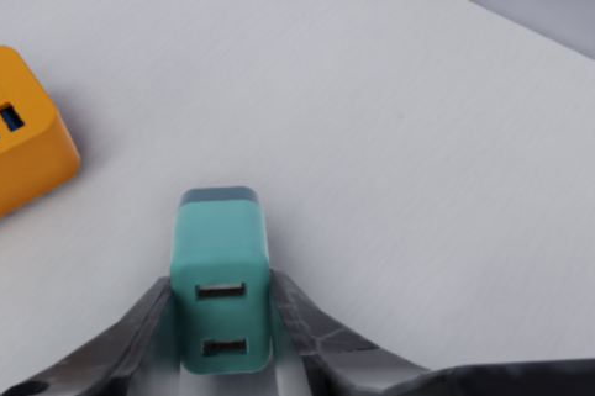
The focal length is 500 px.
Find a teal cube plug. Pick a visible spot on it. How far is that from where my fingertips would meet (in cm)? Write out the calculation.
Where the fingertips would meet: pixel (221, 269), depth ≈ 14.2 cm
Teal cube plug: pixel (240, 316), depth ≈ 13.5 cm
Forward = object depth - fingertip depth = 13.5 - 14.2 = -0.7 cm
Right of the fingertips ≈ 0.6 cm
Down from the fingertips ≈ 1.2 cm
Straight-line distance = √(forward² + right² + down²) = √((-0.7)² + 0.6² + 1.2²) = 1.5 cm
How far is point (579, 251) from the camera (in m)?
0.20
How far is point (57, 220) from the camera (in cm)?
19.6
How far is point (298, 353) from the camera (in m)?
0.09
